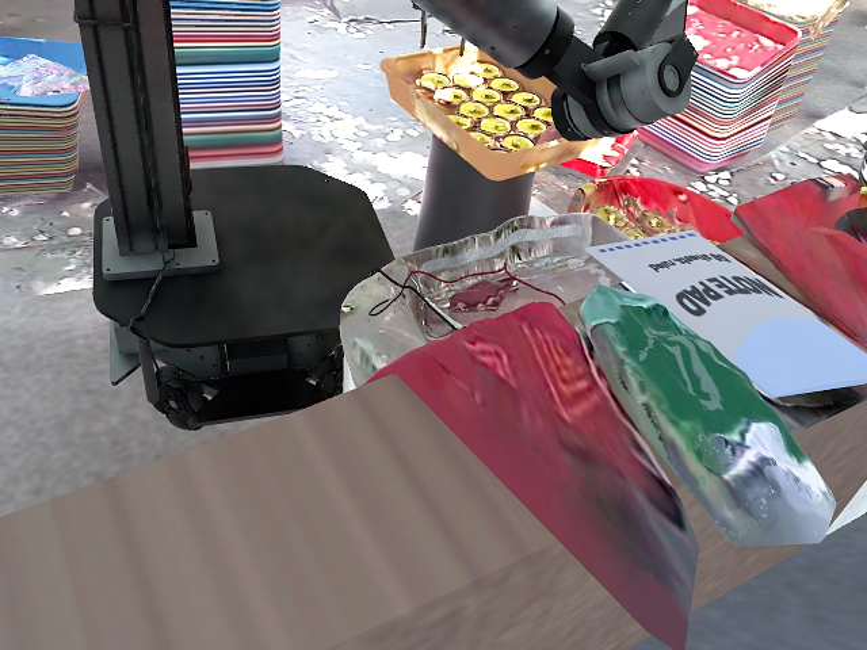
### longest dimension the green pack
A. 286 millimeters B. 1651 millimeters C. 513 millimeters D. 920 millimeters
A

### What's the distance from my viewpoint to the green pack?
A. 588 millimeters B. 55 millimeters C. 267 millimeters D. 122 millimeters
A

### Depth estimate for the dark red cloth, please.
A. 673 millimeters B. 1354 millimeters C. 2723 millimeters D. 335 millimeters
A

